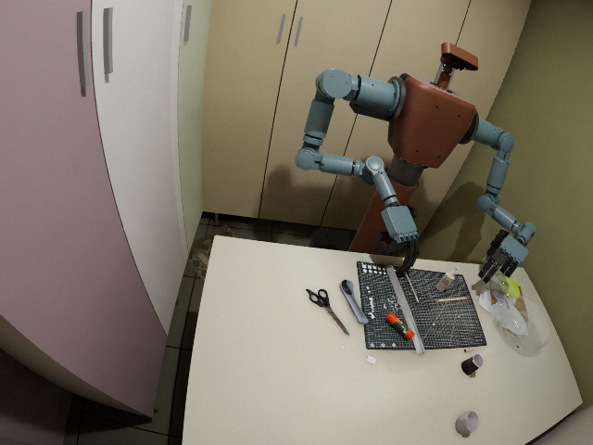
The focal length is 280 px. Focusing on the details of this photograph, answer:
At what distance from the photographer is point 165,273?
1071 mm

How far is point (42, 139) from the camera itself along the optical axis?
0.28 metres

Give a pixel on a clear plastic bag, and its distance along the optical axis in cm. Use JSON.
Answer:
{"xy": [521, 311], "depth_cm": 71.7}

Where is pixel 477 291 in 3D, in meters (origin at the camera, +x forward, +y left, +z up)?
(0.860, -0.682, -0.260)

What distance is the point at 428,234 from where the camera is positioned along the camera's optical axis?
193.7cm

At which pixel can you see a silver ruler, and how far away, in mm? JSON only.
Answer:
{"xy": [394, 279], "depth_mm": 826}

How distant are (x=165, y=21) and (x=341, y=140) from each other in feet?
3.57

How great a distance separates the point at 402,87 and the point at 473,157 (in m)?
1.07

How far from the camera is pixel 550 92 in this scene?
2.771 feet

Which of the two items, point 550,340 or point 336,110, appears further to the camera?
point 336,110

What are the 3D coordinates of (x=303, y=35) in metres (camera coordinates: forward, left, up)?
(1.078, -0.032, 0.868)

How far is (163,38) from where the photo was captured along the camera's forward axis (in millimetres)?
624

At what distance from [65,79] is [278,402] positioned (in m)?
0.75

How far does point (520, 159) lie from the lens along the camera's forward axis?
110.3 centimetres

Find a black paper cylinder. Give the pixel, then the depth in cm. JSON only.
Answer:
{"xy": [472, 363], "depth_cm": 58.9}

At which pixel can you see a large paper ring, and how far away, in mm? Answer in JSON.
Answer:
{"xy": [461, 422], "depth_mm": 477}

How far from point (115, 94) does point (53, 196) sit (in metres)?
0.28

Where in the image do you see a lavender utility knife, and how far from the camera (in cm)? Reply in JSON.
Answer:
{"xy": [348, 286], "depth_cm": 76.8}

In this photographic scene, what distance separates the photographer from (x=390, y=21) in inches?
39.96

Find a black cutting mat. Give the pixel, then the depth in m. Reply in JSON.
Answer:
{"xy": [447, 335], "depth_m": 0.701}

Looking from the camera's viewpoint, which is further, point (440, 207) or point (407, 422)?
point (440, 207)

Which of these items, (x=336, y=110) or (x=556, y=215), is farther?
(x=336, y=110)

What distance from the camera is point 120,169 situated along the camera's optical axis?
0.58 metres
